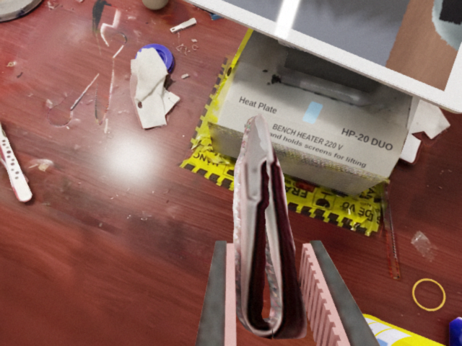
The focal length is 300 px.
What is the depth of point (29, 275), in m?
0.339
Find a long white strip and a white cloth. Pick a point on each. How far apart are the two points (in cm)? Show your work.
Long white strip: pixel (5, 154), depth ~ 36.8 cm
White cloth: pixel (148, 76), depth ~ 37.5 cm
Gap in the image plane ~ 19.8 cm
Depth gap = 37.5 - 36.8 = 0.7 cm
Total distance = sqrt(gap in the image plane**2 + depth gap**2) = sqrt(19.8**2 + 0.7**2) = 19.8 cm
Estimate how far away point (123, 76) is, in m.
0.408
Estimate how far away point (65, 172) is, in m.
0.371
